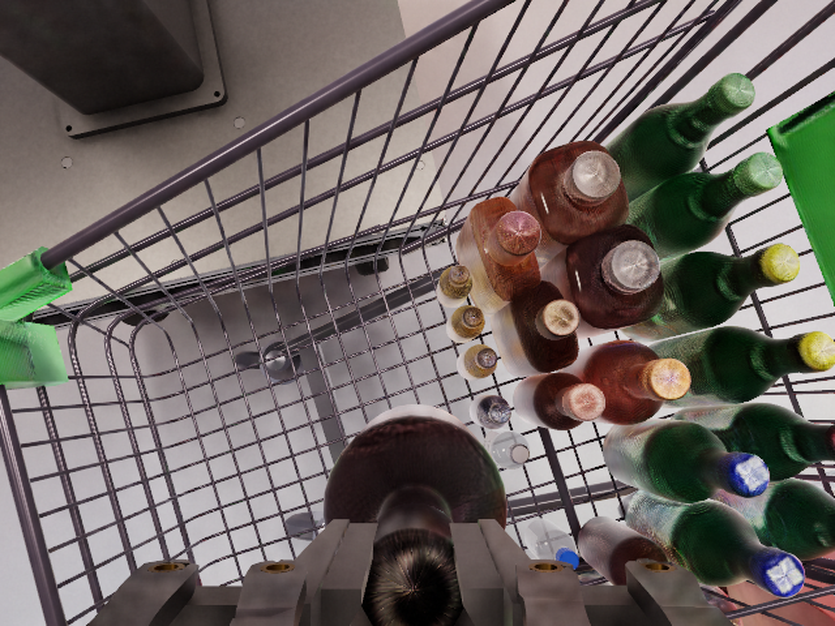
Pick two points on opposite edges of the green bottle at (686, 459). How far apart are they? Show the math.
Physical span ≈ 6.3 cm
Edges: (676, 502), (695, 423)
Span in the image = sqrt((695 - 676)^2 + (502 - 423)^2) = 81 px
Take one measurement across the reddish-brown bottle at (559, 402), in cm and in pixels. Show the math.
Physical span ≈ 4.6 cm
Edges: (559, 372), (559, 430)
Span in the image = 430 - 372 = 58 px
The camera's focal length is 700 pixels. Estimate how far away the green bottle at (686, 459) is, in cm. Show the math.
Distance = focal length * physical span / span in the image = 700 * 6.3 / 81 = 54.4 cm
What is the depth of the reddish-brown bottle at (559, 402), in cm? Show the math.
Distance = focal length * physical span / span in the image = 700 * 4.6 / 58 = 55.5 cm
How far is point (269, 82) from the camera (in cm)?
73.0
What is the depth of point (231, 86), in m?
0.73
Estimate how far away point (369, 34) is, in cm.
73.0
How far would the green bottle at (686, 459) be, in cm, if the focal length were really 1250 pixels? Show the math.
Distance = focal length * physical span / span in the image = 1250 * 6.3 / 81 = 97.2 cm
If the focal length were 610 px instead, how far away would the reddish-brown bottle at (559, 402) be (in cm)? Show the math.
Distance = focal length * physical span / span in the image = 610 * 4.6 / 58 = 48.4 cm
